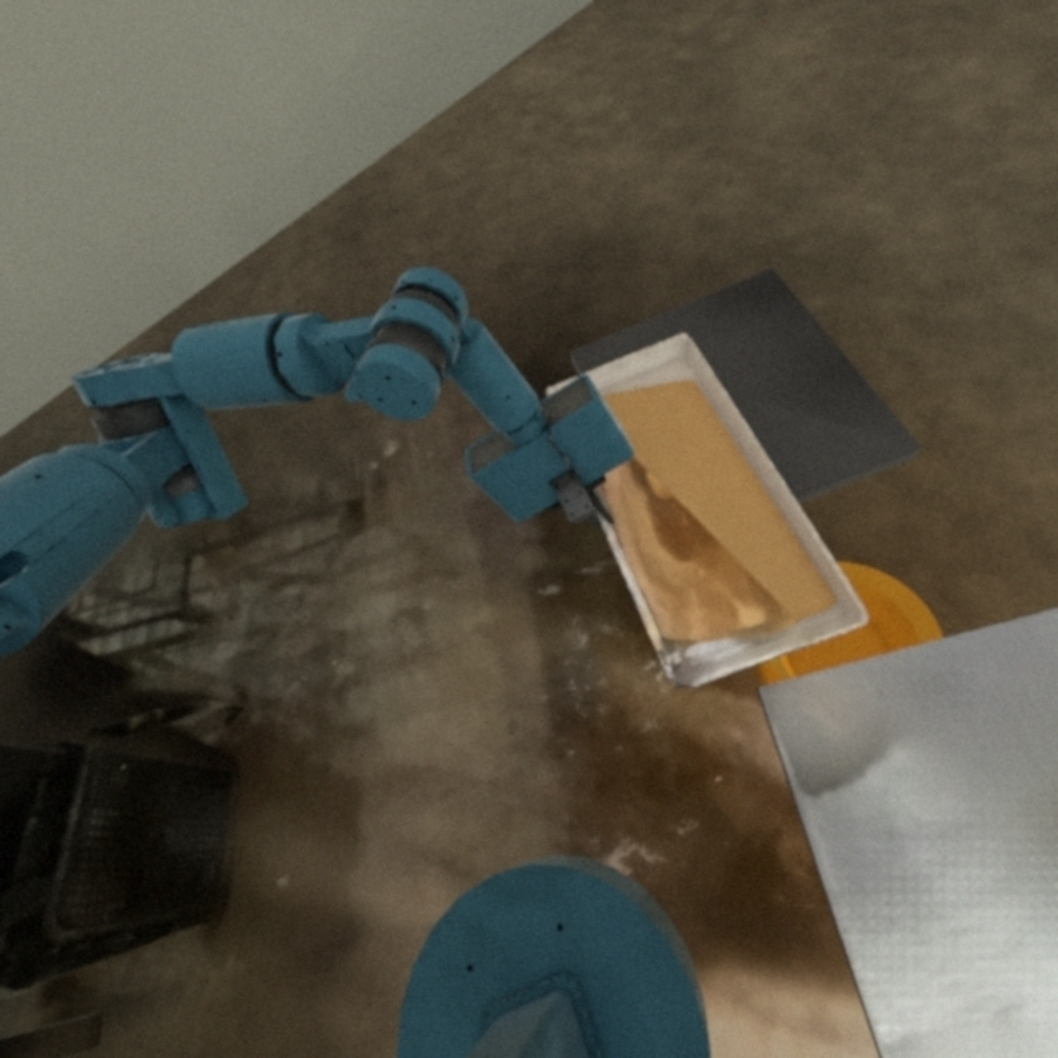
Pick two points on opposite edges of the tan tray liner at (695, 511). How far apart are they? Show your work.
Real size ~ 16.7 cm
Opposite edges: (622, 545), (760, 482)
Apparent size = sqrt((760 - 622)**2 + (545 - 482)**2) = 152 px
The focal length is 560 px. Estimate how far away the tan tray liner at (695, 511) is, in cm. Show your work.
Depth = focal length * real size / apparent size = 560 * 16.7 / 152 = 61.5 cm
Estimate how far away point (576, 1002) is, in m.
0.988
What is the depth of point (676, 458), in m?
0.661
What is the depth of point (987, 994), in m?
0.440
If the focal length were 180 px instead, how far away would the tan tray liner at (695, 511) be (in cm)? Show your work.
Depth = focal length * real size / apparent size = 180 * 16.7 / 152 = 19.8 cm
